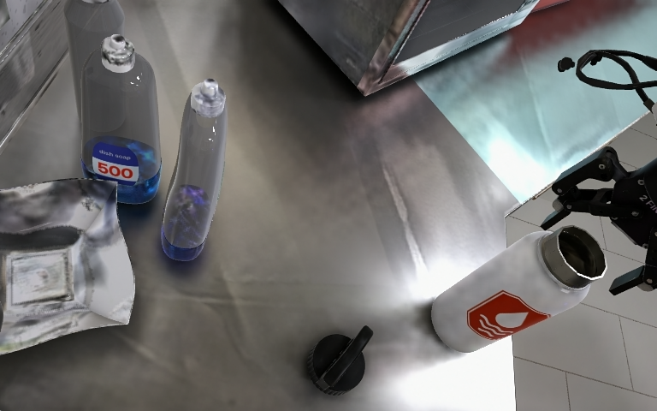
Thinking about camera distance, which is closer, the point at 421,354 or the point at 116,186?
the point at 116,186

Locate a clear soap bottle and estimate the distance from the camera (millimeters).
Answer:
[131, 108], 474 millimeters

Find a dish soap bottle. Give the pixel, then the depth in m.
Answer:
[198,190], 0.470 m

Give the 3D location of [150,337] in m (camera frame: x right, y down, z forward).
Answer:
(-0.201, 0.149, 0.553)

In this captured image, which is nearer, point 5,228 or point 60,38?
point 5,228

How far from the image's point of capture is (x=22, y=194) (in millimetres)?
541

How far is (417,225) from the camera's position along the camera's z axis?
0.76 metres

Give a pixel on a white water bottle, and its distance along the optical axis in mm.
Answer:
[518,301], 540 mm

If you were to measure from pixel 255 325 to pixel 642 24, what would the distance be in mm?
1454

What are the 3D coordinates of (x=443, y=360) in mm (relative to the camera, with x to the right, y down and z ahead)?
(155, 209, 661)

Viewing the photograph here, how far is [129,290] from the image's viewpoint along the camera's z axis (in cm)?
52.3

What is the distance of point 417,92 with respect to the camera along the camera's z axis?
0.93 metres

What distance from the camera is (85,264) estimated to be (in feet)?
1.85

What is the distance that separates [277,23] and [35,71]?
1.364 ft

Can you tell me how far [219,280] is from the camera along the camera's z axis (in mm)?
614

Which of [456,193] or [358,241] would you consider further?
[456,193]

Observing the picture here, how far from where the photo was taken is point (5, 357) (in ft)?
1.64

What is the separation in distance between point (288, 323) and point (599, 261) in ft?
1.19

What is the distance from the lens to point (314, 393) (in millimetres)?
582

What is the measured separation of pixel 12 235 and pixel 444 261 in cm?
56.9
